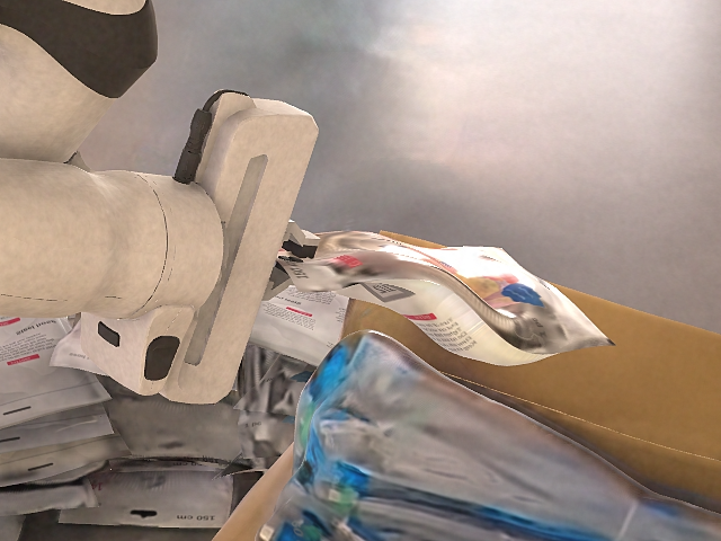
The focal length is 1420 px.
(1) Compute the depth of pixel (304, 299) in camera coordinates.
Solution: 61.3 inches
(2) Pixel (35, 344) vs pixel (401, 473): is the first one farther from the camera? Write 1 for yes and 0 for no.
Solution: 1
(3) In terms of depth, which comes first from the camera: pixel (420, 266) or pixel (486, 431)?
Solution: pixel (420, 266)
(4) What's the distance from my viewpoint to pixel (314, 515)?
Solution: 46.7 inches
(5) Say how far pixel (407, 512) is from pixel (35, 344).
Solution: 20.4 inches
